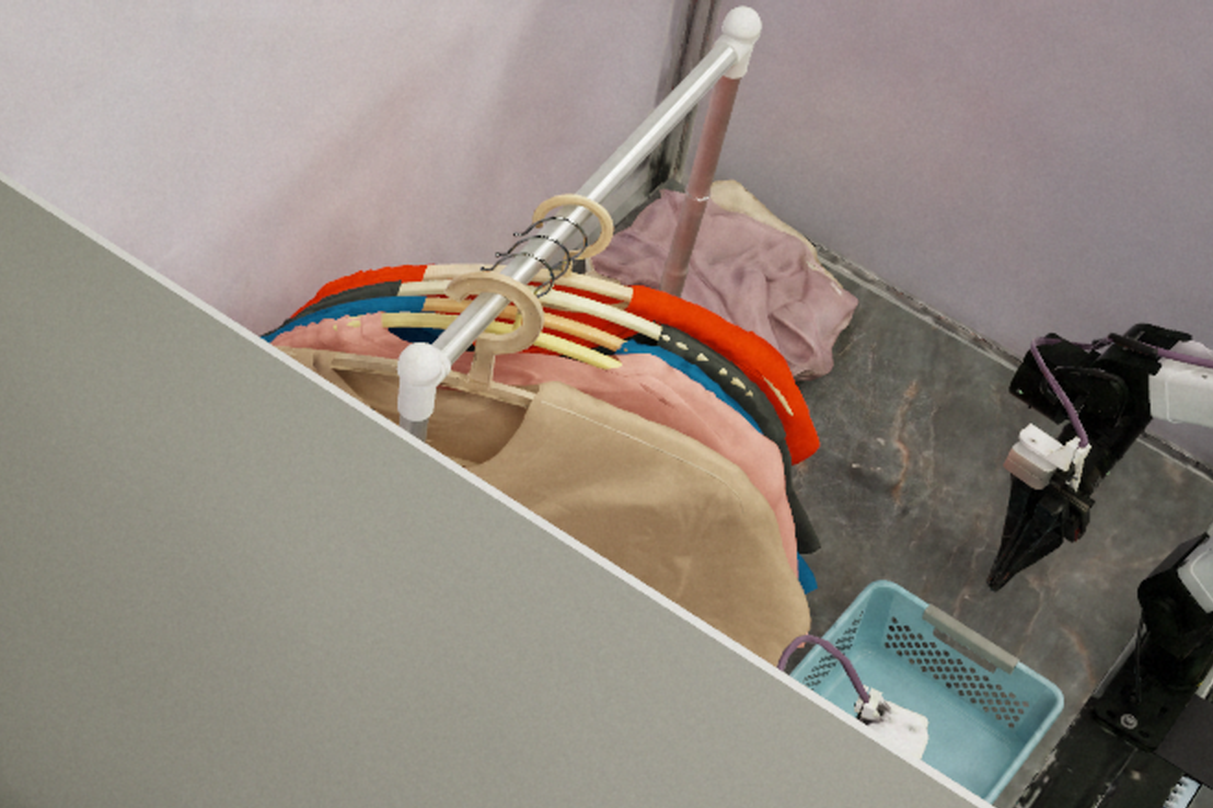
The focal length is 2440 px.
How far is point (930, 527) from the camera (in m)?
2.50
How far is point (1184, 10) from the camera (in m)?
2.36
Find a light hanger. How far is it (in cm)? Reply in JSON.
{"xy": [564, 201], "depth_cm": 192.5}
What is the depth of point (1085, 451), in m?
2.15
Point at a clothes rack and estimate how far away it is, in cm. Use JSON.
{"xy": [739, 23], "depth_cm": 206.5}
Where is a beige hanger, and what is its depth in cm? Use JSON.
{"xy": [462, 286], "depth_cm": 186.4}
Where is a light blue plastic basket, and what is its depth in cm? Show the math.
Location: (958, 722)
Opposite edges: (837, 619), (1032, 752)
Span in pixels = √((1032 - 837)² + (752 - 619)²) = 236 px
True span ≈ 21.7 cm
Distance from the camera = focal length × true span / span in pixels = 2440 × 21.7 / 236 = 224.4 cm
